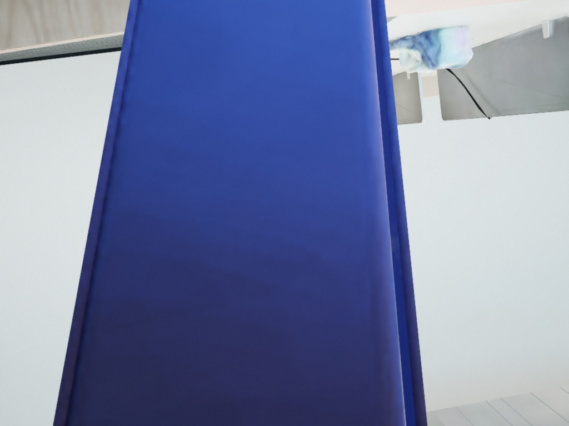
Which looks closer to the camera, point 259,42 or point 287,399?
point 287,399

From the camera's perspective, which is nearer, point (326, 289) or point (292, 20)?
point (326, 289)

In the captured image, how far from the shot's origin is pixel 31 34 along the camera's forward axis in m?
0.679

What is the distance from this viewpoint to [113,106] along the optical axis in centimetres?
8.7

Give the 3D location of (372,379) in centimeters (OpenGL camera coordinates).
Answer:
(0.9, -1.7, -6.7)

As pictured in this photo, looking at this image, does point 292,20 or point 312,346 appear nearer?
point 312,346

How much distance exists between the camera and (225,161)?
3.20 inches

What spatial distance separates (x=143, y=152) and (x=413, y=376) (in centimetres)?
4.3

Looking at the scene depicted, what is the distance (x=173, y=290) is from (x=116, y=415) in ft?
0.048

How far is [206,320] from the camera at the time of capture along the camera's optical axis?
7.1 cm

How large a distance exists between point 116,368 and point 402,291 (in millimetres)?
33

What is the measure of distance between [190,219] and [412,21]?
1853mm

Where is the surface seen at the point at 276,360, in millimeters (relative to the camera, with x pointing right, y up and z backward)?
(-1, -16, -68)

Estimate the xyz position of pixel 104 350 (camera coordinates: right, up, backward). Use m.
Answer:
(-0.020, -0.015, -0.070)

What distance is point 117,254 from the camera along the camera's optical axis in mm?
76

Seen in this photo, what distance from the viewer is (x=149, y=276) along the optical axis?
7.4 cm

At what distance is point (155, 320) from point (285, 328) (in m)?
0.015

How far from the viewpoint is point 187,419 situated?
6.6 cm

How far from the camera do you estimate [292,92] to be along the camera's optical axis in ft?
0.282

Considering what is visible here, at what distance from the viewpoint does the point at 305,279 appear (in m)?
0.073
